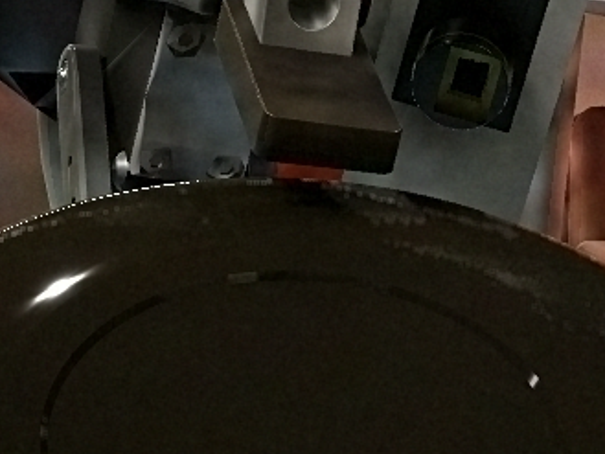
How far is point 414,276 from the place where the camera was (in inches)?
21.63

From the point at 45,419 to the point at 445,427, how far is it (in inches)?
2.17

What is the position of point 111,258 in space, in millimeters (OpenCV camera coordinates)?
(-27, 4, 550)

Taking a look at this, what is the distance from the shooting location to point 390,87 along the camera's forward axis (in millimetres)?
750

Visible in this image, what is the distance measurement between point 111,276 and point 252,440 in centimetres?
3.8

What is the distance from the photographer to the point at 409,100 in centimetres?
75.1

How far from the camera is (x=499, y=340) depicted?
1.772ft

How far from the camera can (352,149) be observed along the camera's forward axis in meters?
0.561

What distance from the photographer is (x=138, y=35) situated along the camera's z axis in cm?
63.8

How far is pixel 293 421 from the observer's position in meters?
0.526

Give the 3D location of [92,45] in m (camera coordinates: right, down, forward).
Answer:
(-0.037, -0.032, 0.667)

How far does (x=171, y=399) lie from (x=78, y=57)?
0.138 metres

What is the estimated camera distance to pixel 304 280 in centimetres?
54.9

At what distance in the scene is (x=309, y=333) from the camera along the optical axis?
54.0 cm

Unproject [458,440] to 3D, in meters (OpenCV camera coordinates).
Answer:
(0.021, 0.029, 0.525)
